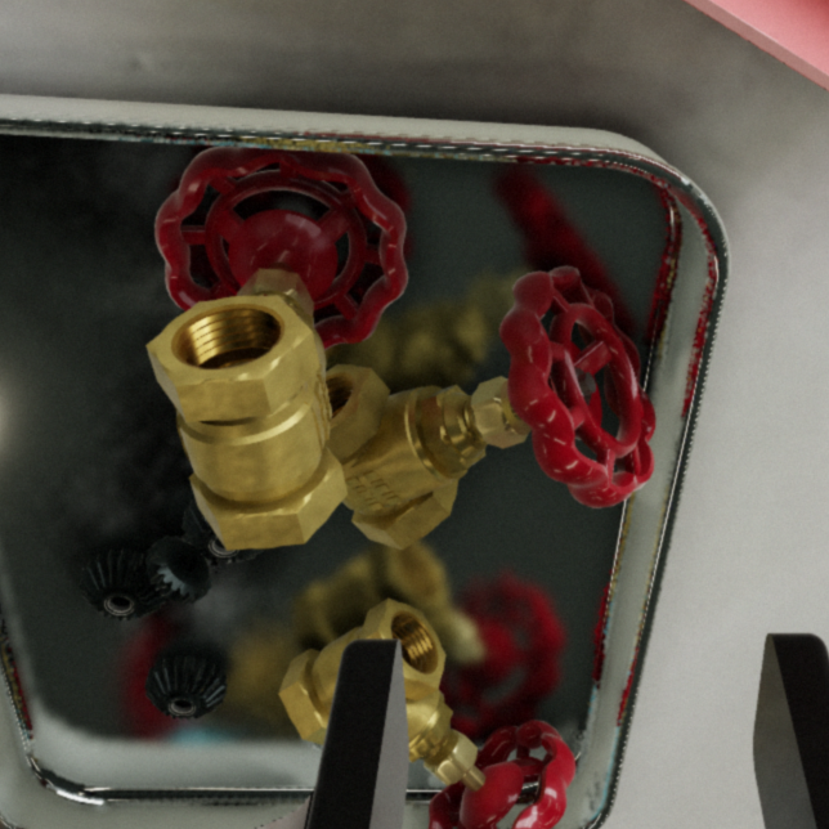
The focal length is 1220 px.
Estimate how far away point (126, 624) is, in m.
0.317
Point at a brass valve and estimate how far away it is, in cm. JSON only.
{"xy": [263, 363], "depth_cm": 18.5}
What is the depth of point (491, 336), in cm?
26.9
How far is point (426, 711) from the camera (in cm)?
31.3
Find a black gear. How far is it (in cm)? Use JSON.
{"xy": [119, 587], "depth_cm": 29.6}
